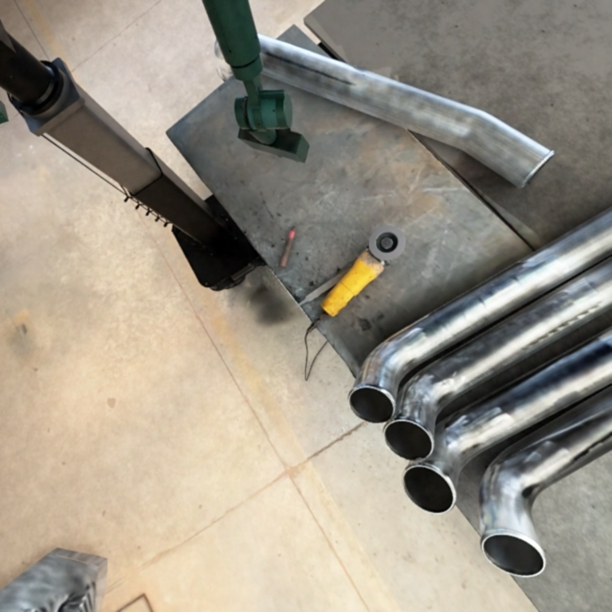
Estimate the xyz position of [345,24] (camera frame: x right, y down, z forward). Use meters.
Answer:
(0.134, -0.956, 0.997)

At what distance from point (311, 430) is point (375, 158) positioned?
1.462 metres

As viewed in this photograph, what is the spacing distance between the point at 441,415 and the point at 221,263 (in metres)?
1.253

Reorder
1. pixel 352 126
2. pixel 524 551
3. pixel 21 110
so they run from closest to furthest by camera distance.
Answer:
1. pixel 524 551
2. pixel 21 110
3. pixel 352 126

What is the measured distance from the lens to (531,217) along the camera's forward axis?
815 millimetres

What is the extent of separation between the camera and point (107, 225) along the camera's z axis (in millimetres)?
2184

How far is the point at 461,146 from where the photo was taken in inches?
32.64

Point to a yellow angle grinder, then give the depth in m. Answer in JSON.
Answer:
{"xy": [362, 270], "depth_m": 0.797}

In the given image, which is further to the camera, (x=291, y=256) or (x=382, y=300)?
(x=291, y=256)

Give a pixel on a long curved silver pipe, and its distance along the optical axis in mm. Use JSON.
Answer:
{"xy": [429, 109], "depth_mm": 809}

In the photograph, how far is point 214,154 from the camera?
1009mm

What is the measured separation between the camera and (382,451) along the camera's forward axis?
65.20 inches

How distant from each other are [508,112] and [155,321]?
2.100 meters

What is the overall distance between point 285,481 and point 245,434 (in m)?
0.359

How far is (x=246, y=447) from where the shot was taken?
5.865 ft

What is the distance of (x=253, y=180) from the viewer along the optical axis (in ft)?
3.188

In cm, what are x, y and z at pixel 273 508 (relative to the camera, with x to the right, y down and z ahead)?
(-18.8, 118.2, 171.2)

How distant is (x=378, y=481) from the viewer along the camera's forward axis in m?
1.638

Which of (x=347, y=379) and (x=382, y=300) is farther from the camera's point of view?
(x=347, y=379)
